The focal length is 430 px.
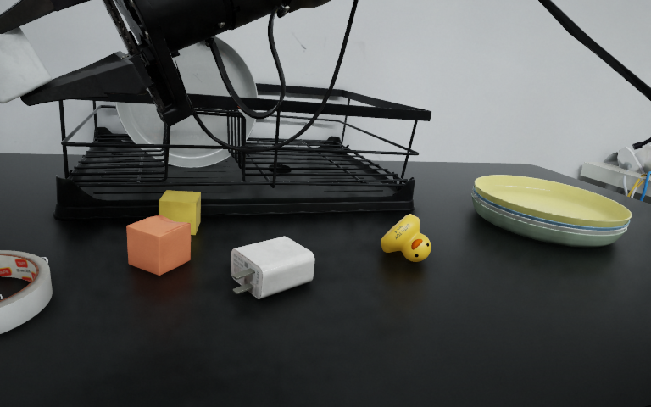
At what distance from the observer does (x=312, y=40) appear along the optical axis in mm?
735

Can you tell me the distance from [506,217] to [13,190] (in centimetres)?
56.8

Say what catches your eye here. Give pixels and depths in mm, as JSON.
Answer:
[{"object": "yellow plate", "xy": [565, 202], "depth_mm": 602}, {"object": "black dish rack", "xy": [380, 105], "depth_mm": 634}, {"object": "yellow rubber duck", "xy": [408, 238], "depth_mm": 401}, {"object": "pale green plate", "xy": [592, 242], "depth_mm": 480}, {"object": "orange cube", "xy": [155, 234], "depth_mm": 331}]

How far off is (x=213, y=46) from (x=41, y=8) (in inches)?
4.05

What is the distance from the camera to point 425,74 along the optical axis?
0.829 meters

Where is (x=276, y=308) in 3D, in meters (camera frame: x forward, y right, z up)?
(0.315, -0.036, -0.077)

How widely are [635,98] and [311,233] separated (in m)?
1.014

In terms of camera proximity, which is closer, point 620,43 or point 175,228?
point 175,228

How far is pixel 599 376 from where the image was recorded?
0.279 metres

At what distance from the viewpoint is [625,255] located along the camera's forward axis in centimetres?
48.6

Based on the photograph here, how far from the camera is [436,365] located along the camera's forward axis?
0.893 ft

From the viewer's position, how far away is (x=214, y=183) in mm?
462

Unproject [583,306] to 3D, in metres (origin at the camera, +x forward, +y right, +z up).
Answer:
(0.364, 0.220, -0.088)

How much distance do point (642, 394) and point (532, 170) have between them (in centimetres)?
69.5

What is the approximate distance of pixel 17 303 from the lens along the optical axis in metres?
0.262

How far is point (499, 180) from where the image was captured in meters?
0.633

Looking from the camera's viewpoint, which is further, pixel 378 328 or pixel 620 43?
pixel 620 43

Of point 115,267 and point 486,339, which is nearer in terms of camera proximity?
point 486,339
